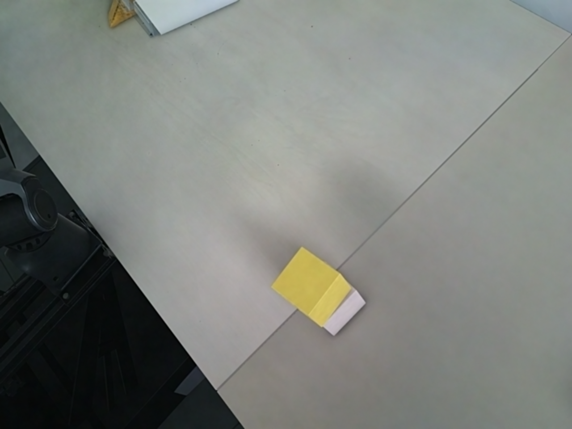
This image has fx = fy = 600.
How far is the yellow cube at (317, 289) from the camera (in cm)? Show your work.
Actual size ≈ 8.2 cm
Edge pixels: (286, 265), (338, 305)
Apparent size = √((338 - 286)² + (305 - 265)²) = 66 px
Distance from the camera = focal length × actual size / apparent size = 600 × 8.2 / 66 = 74.5 cm
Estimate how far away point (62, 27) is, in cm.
118.9
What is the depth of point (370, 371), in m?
0.745
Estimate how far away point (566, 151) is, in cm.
77.5
